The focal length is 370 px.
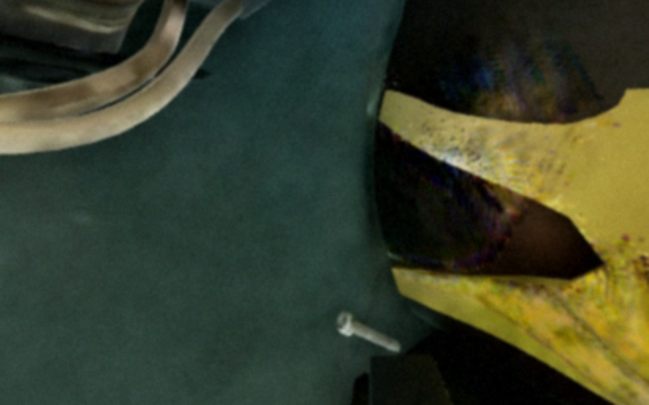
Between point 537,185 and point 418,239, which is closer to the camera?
point 537,185

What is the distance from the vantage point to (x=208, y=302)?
8.8cm

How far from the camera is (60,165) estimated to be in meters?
0.068

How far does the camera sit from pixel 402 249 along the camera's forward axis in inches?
4.08

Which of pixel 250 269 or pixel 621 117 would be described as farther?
pixel 250 269

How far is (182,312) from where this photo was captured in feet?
0.281

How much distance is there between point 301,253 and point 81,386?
1.94 inches

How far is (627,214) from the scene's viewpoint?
0.052 m

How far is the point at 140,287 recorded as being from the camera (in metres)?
0.080

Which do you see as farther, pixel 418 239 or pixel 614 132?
pixel 418 239

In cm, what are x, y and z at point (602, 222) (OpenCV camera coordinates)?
(4.4, 0.3, 5.5)

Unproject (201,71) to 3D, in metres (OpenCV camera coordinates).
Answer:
(-0.022, -0.024, 0.066)

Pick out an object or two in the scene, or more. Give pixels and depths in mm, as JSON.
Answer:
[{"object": "silver screw", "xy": [358, 329], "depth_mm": 107}]

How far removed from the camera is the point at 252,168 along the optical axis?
8.6 centimetres

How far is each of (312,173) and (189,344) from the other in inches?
1.85

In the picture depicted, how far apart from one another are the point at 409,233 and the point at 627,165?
0.053 meters

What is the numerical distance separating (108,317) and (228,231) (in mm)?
27

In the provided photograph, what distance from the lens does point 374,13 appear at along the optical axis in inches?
3.66
